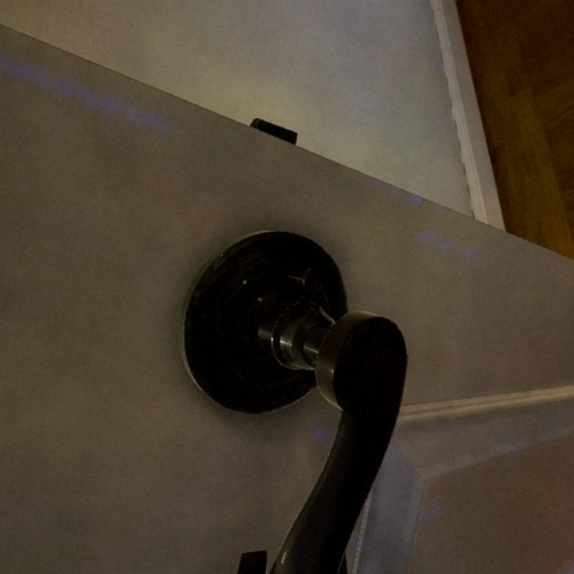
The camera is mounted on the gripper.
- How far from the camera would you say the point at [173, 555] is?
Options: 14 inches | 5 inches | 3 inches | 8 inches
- 5 inches
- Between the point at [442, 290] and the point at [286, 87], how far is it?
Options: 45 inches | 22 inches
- 22 inches
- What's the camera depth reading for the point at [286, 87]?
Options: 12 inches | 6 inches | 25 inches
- 25 inches
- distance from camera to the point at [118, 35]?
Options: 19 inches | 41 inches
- 19 inches
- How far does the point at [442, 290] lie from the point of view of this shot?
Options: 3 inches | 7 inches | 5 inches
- 7 inches
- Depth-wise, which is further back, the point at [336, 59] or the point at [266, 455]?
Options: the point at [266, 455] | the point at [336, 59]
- the point at [336, 59]
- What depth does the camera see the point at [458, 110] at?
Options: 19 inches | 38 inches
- 38 inches
